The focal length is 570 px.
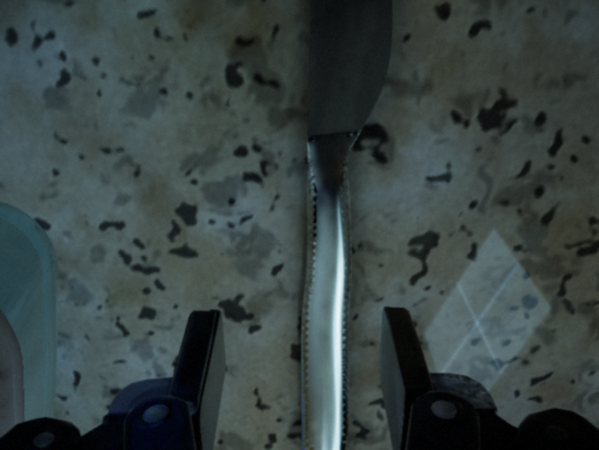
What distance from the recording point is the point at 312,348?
188mm

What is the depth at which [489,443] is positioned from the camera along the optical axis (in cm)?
10.4

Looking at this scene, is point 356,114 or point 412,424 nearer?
point 412,424

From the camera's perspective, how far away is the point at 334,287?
17.8 centimetres

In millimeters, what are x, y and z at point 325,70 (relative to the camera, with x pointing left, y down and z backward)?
(-7, -42, -154)

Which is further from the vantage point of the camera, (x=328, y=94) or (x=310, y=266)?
(x=310, y=266)

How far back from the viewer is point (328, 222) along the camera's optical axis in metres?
0.169

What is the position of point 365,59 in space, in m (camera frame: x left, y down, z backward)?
(-0.018, -0.044, -0.152)

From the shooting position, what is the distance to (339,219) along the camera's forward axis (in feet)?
0.554

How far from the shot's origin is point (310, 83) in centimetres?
15.5

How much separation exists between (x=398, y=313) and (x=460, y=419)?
0.139 feet

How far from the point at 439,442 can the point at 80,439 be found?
63 millimetres

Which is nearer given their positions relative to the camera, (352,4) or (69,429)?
(69,429)

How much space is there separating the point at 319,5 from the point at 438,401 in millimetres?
101

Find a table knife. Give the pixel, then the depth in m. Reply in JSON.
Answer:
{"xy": [349, 53], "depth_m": 0.152}

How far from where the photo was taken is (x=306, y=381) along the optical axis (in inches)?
7.63

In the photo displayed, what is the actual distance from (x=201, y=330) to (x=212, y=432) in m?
0.023

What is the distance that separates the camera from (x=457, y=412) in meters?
0.104
